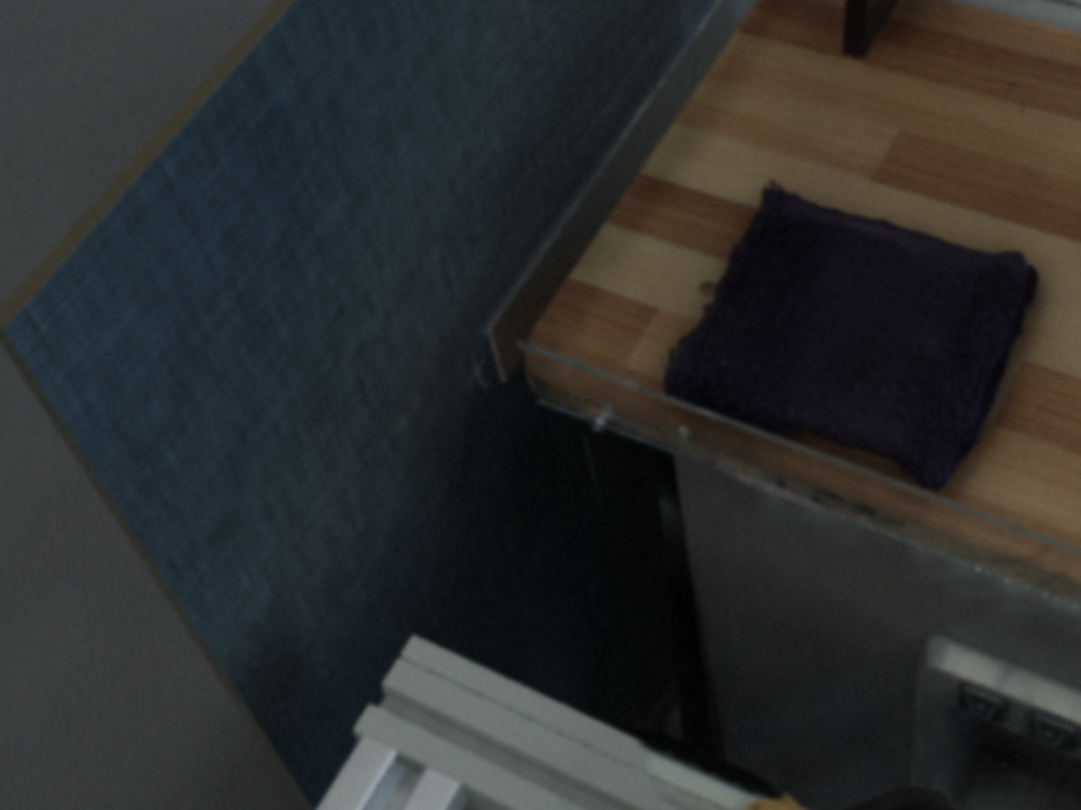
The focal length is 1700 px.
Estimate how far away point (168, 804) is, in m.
1.11
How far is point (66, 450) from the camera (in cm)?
131.0
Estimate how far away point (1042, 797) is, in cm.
77.8
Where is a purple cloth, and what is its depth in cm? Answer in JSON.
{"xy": [765, 350], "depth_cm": 61.3}
